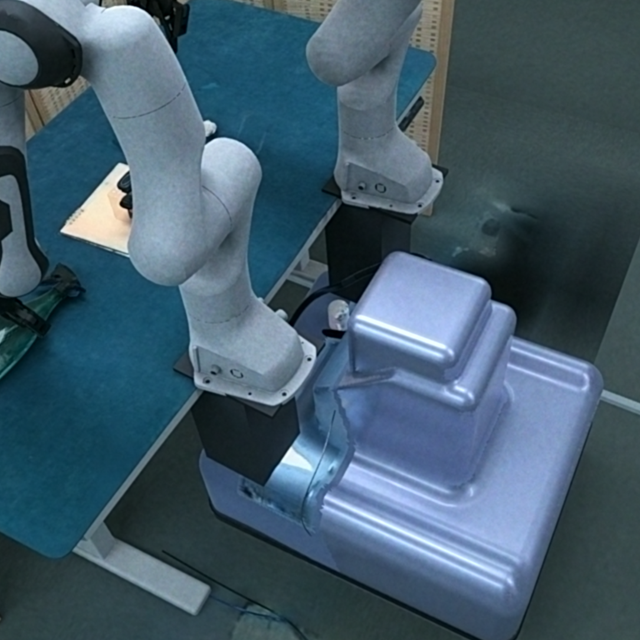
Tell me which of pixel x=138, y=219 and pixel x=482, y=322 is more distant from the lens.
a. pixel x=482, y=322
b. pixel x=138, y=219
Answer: a.
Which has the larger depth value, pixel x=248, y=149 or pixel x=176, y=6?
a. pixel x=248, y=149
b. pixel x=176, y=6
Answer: b.
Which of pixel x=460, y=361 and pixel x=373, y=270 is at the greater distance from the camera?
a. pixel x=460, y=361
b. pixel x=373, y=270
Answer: b.
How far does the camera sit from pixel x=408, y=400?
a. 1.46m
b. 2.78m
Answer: a.
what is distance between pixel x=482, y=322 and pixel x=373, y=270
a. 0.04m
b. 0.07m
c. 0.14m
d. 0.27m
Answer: d.
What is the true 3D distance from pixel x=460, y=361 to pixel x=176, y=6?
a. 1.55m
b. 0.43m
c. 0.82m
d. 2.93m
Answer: c.
